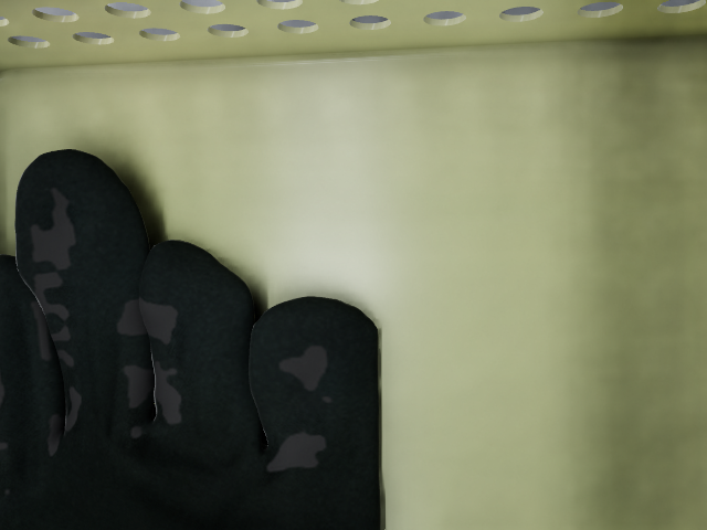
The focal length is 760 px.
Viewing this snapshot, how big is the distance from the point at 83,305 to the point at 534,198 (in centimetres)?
10.6

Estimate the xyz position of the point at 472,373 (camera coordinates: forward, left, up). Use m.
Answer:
(0.176, -0.028, -0.025)

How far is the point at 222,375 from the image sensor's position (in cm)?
17.3

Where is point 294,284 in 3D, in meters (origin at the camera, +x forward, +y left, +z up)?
(0.180, 0.014, -0.005)

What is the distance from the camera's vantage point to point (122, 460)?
0.176 metres

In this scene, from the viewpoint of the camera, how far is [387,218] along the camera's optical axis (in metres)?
0.175

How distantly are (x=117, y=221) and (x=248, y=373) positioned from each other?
0.149 ft

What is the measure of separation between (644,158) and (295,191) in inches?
3.08

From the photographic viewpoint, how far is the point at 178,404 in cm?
17.6

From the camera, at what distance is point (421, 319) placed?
17.7 centimetres

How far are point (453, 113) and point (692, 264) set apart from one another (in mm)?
62

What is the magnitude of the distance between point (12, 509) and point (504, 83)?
0.152 m

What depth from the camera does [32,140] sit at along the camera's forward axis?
0.186m

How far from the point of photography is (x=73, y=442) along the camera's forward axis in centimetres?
18.1

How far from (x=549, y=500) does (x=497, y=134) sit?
0.280 feet

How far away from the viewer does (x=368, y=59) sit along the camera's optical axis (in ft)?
0.564

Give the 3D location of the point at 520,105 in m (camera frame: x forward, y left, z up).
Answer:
(0.168, -0.037, 0.035)

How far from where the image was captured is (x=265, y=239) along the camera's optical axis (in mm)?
180
